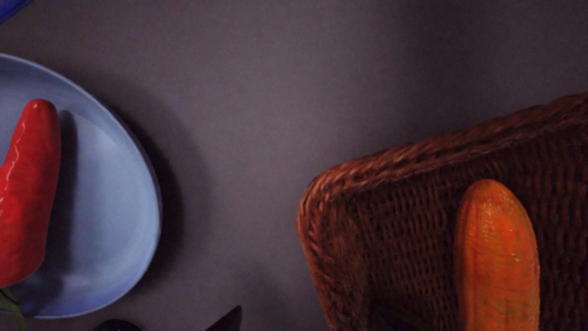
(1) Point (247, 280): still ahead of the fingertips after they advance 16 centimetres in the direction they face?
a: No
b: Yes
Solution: a
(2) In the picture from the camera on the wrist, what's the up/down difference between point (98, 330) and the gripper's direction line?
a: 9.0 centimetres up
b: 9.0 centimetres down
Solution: b
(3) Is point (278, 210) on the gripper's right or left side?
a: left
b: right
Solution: a
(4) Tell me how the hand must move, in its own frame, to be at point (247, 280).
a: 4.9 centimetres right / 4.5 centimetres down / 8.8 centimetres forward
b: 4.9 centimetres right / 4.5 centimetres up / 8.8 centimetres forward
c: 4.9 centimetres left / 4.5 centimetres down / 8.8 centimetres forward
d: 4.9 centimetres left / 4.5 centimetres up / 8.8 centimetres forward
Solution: c
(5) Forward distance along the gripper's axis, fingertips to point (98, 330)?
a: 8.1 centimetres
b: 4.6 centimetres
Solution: a
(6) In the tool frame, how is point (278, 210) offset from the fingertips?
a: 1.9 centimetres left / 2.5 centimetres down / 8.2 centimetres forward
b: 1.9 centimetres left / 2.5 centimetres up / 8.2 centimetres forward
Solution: b
